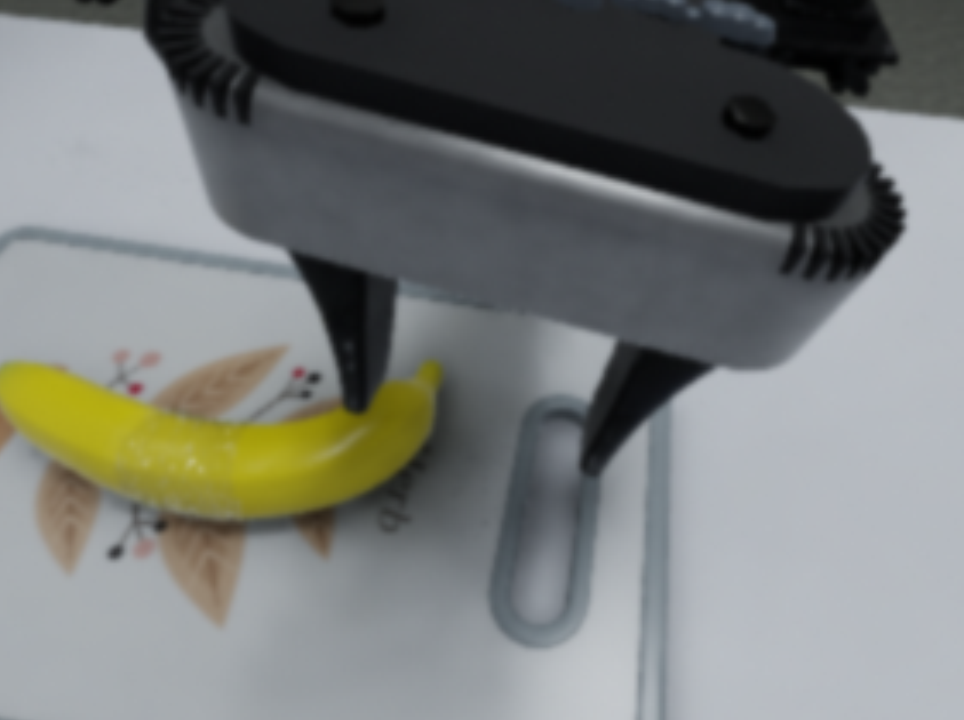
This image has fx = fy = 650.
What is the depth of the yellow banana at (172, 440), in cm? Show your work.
Real size ≈ 15.0 cm
Edge pixels: (28, 440), (425, 440)
Size in pixels = 425 - 28 = 397 px
Distance = focal length · real size / size in pixels = 650 · 15.0 / 397 = 24.6 cm
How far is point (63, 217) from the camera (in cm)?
37.9
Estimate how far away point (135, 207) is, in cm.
38.8
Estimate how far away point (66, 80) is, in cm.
47.2
